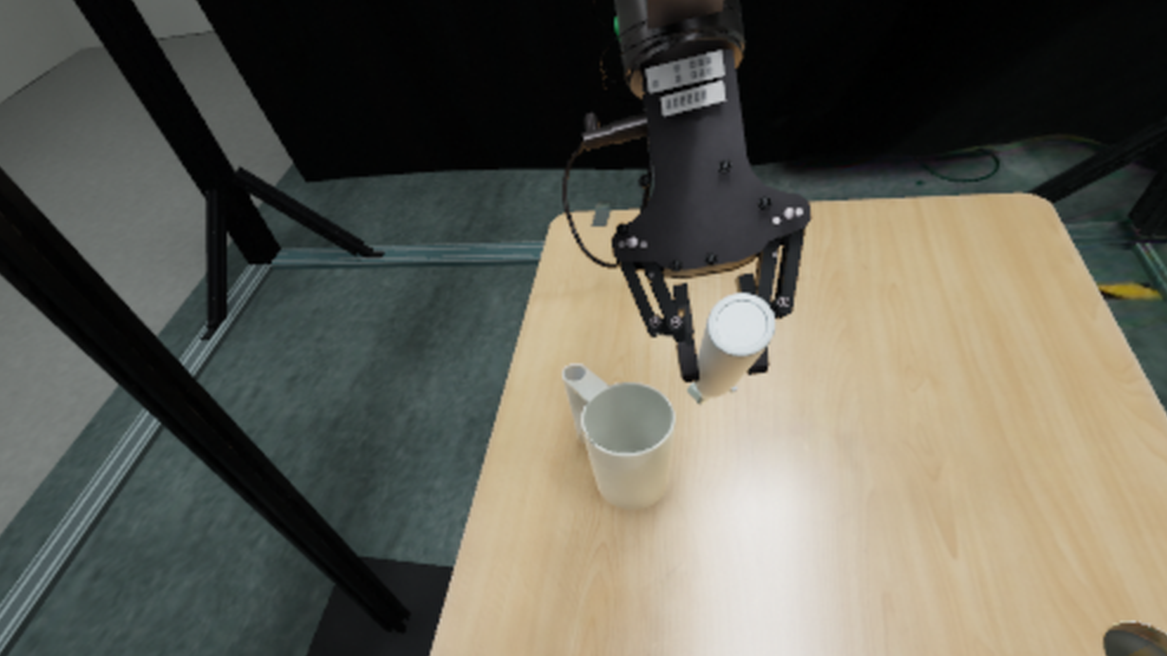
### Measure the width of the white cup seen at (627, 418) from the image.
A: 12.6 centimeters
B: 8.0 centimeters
B

